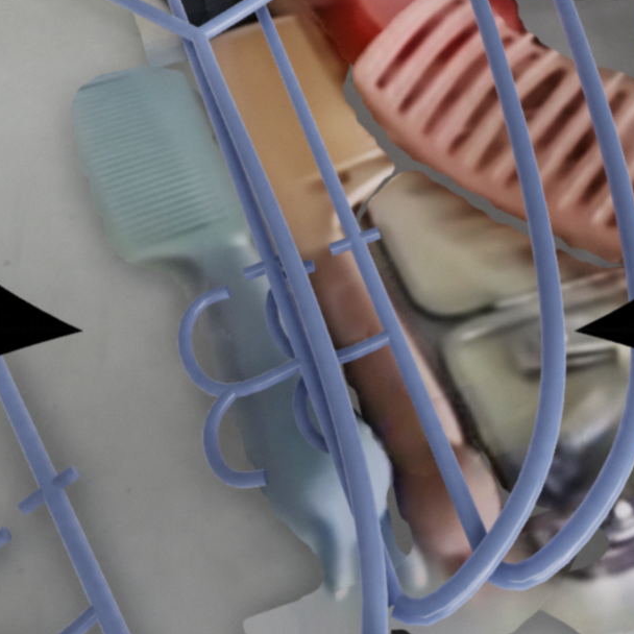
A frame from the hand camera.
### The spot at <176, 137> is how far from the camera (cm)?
22.3 cm

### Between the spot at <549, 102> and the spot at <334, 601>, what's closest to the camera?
The spot at <334, 601>

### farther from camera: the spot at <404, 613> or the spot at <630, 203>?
The spot at <630, 203>

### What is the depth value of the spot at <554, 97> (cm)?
21.1 cm

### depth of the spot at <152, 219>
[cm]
20.2 cm

